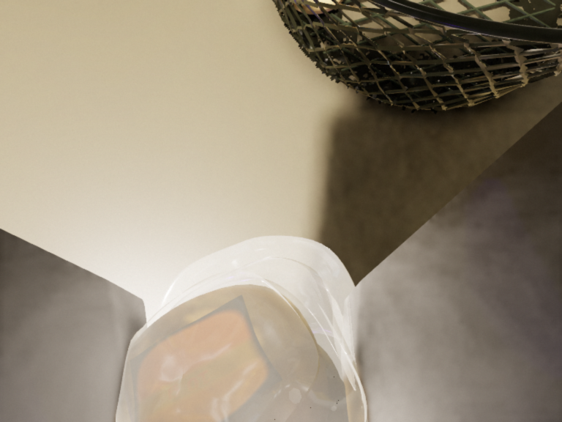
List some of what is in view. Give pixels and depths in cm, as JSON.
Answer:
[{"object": "black wire basket", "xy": [526, 36], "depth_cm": 11.6}]

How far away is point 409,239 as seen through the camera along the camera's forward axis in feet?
0.157

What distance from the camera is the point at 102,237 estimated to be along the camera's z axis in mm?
220

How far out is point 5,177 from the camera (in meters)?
0.223

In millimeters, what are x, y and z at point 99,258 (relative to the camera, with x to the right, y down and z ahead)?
(-66, 18, 219)

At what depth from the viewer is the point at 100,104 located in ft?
0.745

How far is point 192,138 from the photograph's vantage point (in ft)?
0.740

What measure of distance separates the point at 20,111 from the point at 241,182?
8.8cm

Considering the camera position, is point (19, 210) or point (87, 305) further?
point (19, 210)

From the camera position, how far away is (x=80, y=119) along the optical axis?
0.226 meters

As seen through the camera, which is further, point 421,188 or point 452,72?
point 421,188

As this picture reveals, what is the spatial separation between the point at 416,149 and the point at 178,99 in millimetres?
92

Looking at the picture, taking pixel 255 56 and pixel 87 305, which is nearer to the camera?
pixel 87 305

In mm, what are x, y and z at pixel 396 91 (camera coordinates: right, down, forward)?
(39, -40, 200)

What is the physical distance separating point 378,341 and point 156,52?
0.194m

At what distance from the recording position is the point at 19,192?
22.2 cm

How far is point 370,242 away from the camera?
0.220 m

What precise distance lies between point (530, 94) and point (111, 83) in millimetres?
160
